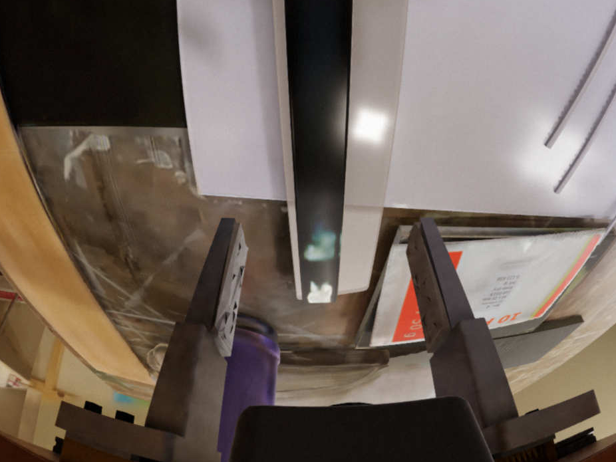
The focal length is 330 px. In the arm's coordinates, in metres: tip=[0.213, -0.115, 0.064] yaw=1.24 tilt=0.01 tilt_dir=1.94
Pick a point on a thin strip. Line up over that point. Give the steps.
Thin strip: pixel (604, 47)
Where the gripper would land: (322, 141)
Error right in the image ~ 0.158 m
Error up in the image ~ 0.065 m
Image right, in the arm's axes = (cos(yaw), sin(yaw)) = (cos(1.24), sin(1.24)) = (0.325, 0.946)
Image up, in the arm's axes = (-sin(yaw), cos(yaw)) = (-0.946, 0.325)
Move = error right * image right + error up * image up = 0.158 * (0.325, 0.946) + 0.065 * (-0.946, 0.325) = (-0.010, 0.171) m
New position = tip + move = (0.213, -0.115) + (-0.010, 0.171) = (0.203, 0.056) m
Length of the move = sqrt((-0.010)**2 + 0.171**2) = 0.171 m
Lined up to begin with (within 0.02 m)? 0.171 >= 0.02, so no
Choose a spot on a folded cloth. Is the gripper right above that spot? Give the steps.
Folded cloth: pixel (318, 363)
Where the gripper would land: (322, 141)
Error right in the image ~ 0.002 m
Error up in the image ~ -0.270 m
Image right, in the arm's axes = (cos(yaw), sin(yaw)) = (cos(1.24), sin(1.24)) = (0.325, 0.946)
Image up, in the arm's axes = (-sin(yaw), cos(yaw)) = (-0.946, 0.325)
Move = error right * image right + error up * image up = 0.002 * (0.325, 0.946) + (-0.270) * (-0.946, 0.325) = (0.256, -0.086) m
New position = tip + move = (0.213, -0.115) + (0.256, -0.086) = (0.469, -0.201) m
Length of the move = sqrt(0.256**2 + (-0.086)**2) = 0.270 m
Lined up (within 0.02 m)? 0.270 >= 0.02, so no
